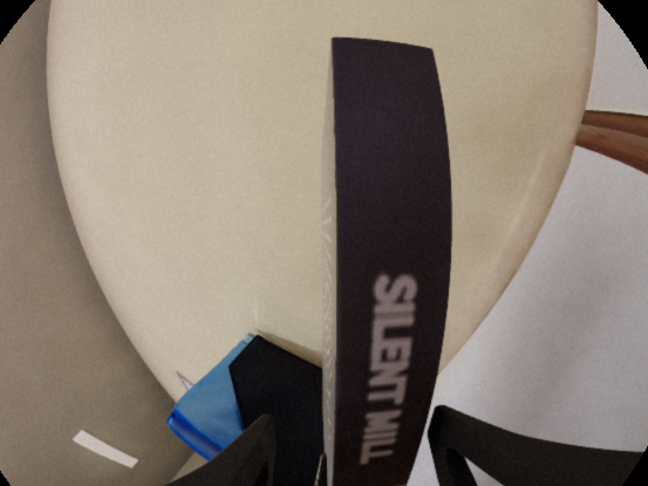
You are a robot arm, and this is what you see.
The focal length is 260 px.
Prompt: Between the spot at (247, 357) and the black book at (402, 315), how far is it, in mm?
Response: about 461 millimeters

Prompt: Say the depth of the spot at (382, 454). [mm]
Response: about 59 millimeters

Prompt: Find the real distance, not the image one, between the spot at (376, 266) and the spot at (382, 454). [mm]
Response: about 58 millimeters

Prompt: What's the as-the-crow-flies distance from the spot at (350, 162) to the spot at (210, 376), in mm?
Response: about 464 millimeters

